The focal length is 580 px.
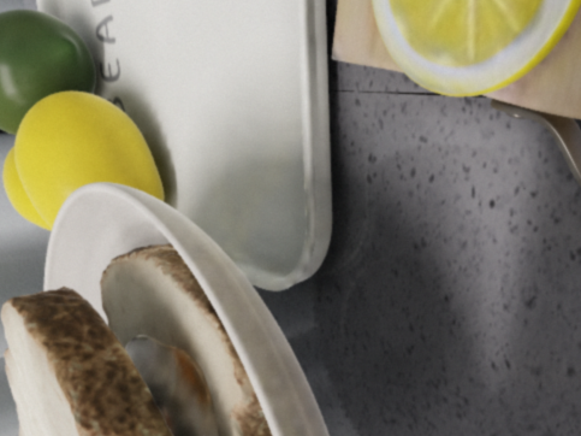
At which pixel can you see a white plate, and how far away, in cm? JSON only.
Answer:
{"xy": [137, 214], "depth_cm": 19.2}

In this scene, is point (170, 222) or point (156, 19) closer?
point (170, 222)

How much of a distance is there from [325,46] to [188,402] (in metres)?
0.118

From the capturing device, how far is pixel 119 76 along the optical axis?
33.4 cm

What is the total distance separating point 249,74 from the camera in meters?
0.234

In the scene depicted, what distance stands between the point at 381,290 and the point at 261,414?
0.066 meters

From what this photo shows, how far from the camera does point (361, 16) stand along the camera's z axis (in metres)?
0.162

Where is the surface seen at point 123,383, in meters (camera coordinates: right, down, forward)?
(-0.041, 0.041, 0.146)

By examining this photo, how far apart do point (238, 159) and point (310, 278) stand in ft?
0.197

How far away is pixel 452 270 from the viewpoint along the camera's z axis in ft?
0.564

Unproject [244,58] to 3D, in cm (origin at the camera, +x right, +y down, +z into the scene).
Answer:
(-1.7, -6.2, 23.5)

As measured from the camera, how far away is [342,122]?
0.202 metres

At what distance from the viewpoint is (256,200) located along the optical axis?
0.244 metres

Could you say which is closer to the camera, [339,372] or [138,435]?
[138,435]

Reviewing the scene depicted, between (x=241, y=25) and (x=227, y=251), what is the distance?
97mm

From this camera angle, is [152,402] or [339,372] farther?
[339,372]

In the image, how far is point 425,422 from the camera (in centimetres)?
19.1

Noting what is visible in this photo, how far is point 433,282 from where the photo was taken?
0.179 m
